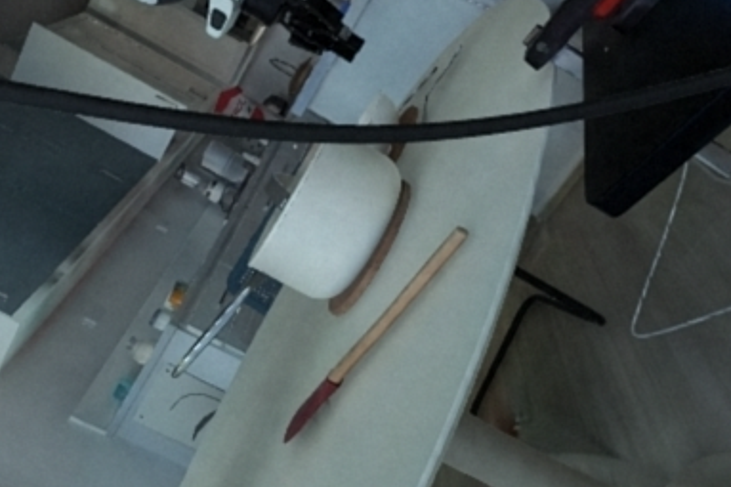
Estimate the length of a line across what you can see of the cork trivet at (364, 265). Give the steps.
True size ≈ 16.9 cm
Opposite edges: (335, 314), (410, 191)
Apparent size = √((410 - 335)² + (314 - 191)²) = 144 px
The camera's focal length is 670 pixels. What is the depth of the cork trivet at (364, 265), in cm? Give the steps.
Depth = focal length · true size / apparent size = 670 · 16.9 / 144 = 78.6 cm
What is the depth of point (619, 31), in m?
0.491
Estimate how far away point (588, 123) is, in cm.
46.6
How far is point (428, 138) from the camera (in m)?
0.139
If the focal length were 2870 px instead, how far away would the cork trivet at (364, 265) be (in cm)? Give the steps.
Depth = focal length · true size / apparent size = 2870 · 16.9 / 144 = 336.8 cm
